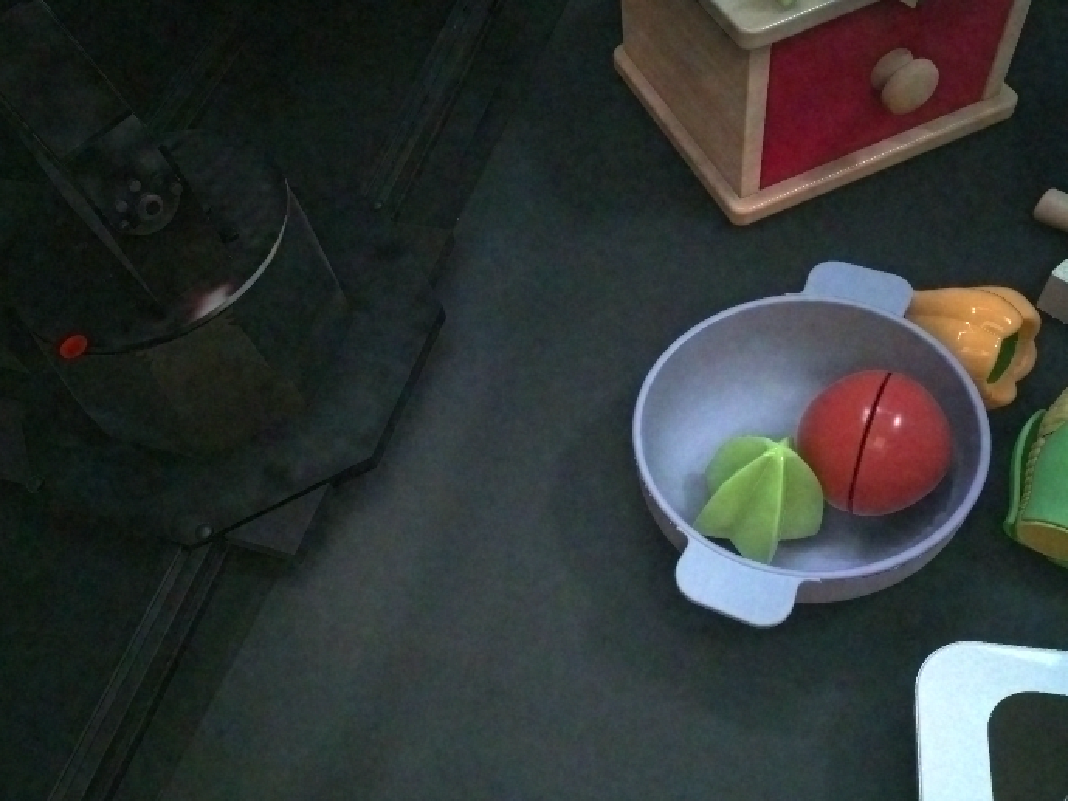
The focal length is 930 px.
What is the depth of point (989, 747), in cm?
28.2
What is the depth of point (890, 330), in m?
0.353
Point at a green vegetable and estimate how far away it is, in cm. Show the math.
Location: (761, 491)
Opposite edges: (706, 483), (822, 510)
Span in pixels = √((822 − 706)² + (510 − 483)²) = 119 px
Physical span ≈ 4.5 cm
Depth = focal length × physical span / span in pixels = 930 × 4.5 / 119 = 35.2 cm
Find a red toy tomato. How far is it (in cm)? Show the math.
Location: (887, 476)
Opposite edges: (889, 512), (925, 389)
Span in pixels = √((925 − 889)² + (512 − 389)²) = 128 px
Physical span ≈ 4.5 cm
Depth = focal length × physical span / span in pixels = 930 × 4.5 / 128 = 32.7 cm
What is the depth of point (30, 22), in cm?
28.8
